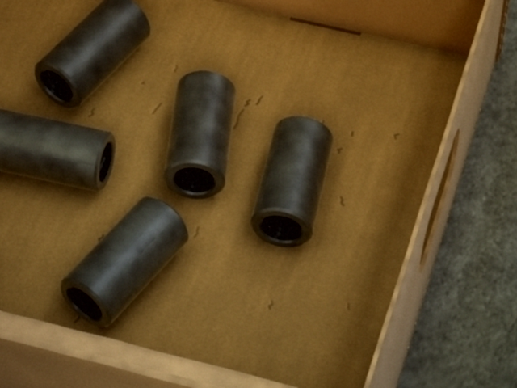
Tip to tip, the dark grey sleeve at <97, 289> measures about 39 millimeters.
The true width of the dark grey sleeve at <97, 289> is 18 millimeters.
The dark grey sleeve at <97, 289> is at a depth of 467 millimeters.
